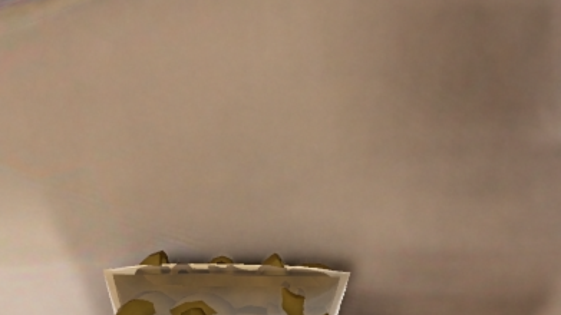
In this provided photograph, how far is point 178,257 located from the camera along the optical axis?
4.02 inches

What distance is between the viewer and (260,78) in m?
0.08

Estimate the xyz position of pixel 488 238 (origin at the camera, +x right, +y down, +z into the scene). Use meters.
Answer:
(0.044, 0.017, 0.106)

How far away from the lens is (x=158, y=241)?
9.8cm

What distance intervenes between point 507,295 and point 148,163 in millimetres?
92

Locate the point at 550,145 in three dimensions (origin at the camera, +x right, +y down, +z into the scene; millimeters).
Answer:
(48, -2, 91)

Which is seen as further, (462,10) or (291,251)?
(291,251)

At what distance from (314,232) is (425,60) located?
1.65 inches

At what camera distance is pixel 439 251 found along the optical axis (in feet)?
0.35

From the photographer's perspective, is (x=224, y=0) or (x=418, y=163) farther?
(x=418, y=163)

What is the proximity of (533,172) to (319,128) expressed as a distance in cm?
4.3

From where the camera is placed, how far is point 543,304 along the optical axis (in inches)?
4.86

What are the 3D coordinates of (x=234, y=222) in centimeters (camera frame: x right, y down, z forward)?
(-1.0, 1.4, 9.7)

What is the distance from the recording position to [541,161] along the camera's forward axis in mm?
93

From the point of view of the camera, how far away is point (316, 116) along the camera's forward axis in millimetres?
82

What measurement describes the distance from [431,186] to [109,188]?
0.205 feet

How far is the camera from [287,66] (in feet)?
0.25

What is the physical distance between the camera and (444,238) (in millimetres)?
105

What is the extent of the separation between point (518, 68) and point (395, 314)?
69mm

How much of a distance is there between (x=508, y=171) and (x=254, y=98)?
5.1 centimetres
